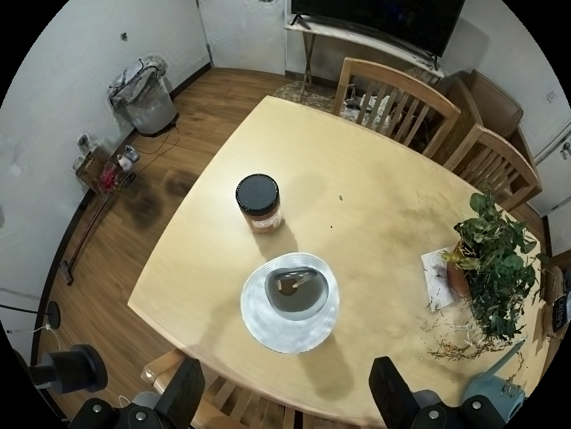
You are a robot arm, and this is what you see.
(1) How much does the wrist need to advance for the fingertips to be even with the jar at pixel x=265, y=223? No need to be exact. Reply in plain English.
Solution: Depth-wise, along the approach, the jar at pixel x=265, y=223 lies in front of the fingers by 11 inches.
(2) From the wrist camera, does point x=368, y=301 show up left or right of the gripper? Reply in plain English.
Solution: Measured against the claw, point x=368, y=301 lies right.
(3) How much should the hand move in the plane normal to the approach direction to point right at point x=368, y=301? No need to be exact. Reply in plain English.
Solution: The in-plane displacement from the gripper axis to point x=368, y=301 amounts to 7 inches to the right and 5 inches down.
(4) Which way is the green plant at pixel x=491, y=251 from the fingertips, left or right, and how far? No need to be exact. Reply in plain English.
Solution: The lateral shift required before the jaws line up with the green plant is 16 inches to the right.
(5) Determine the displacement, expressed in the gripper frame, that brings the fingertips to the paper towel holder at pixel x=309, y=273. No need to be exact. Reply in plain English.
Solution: My fingers reach the paper towel holder once I move 1 inch to the right, 1 inch up and 2 inches forward.
